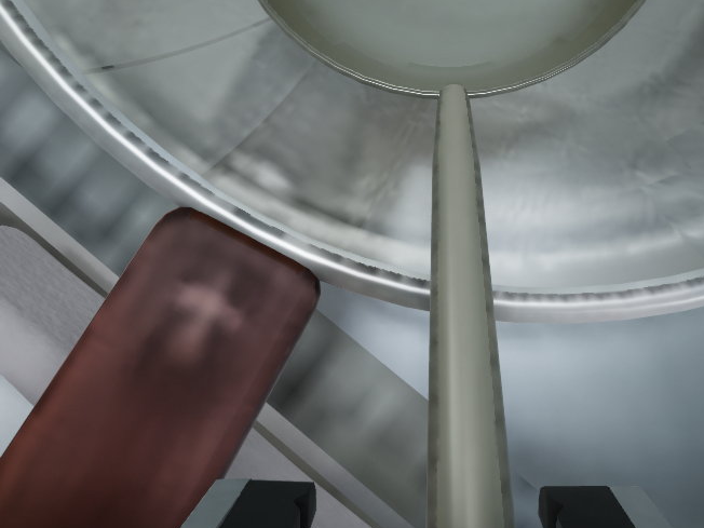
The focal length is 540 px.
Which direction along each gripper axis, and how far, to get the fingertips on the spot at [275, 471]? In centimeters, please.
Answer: 4.4cm to the left, 2.9cm down, 7.1cm forward
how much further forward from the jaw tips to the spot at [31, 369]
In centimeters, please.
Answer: approximately 4.2cm
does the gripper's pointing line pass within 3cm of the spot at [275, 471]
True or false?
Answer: false
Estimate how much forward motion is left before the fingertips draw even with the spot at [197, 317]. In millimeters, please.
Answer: approximately 29mm
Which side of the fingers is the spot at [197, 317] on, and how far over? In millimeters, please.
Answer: 48mm to the left
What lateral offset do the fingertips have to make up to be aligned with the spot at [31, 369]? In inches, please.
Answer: 3.7in to the left
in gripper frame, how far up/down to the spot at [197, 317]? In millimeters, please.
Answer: 26mm up
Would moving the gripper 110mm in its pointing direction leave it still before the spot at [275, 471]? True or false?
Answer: false
